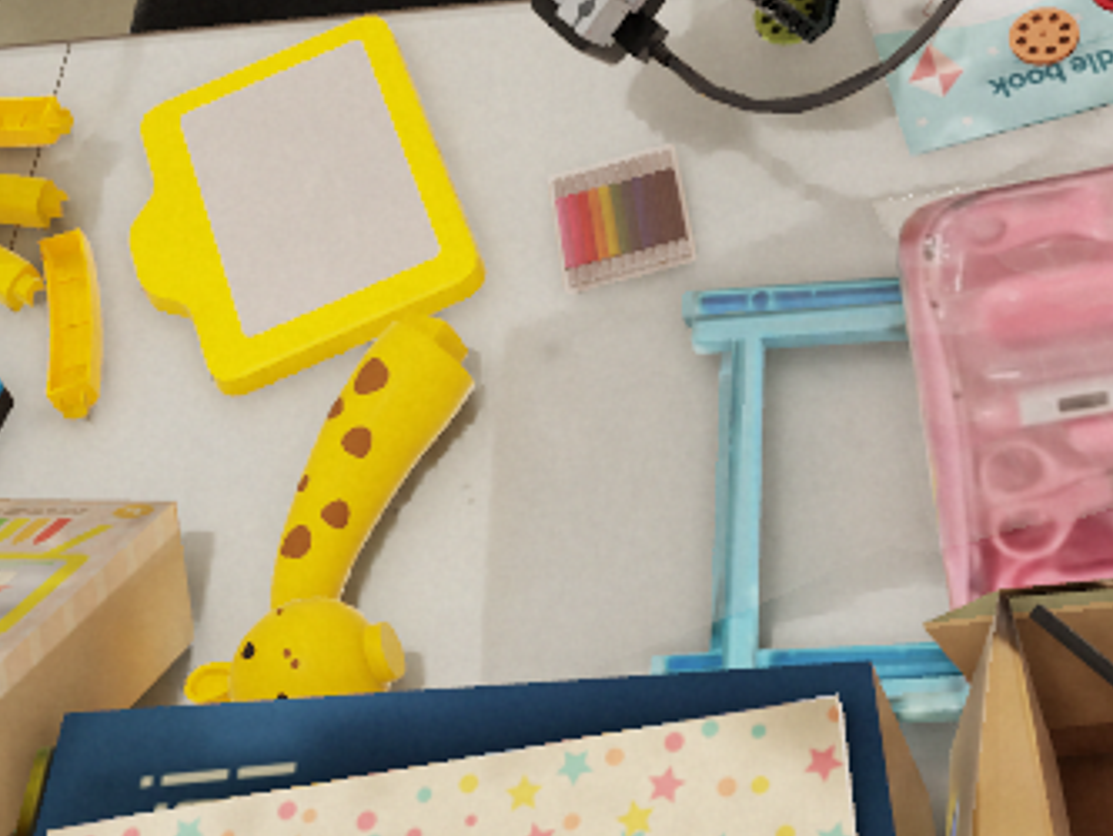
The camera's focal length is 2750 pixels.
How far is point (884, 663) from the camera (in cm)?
101.9
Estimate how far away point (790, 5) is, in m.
1.143
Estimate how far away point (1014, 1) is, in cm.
121.7
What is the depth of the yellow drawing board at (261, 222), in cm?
123.2
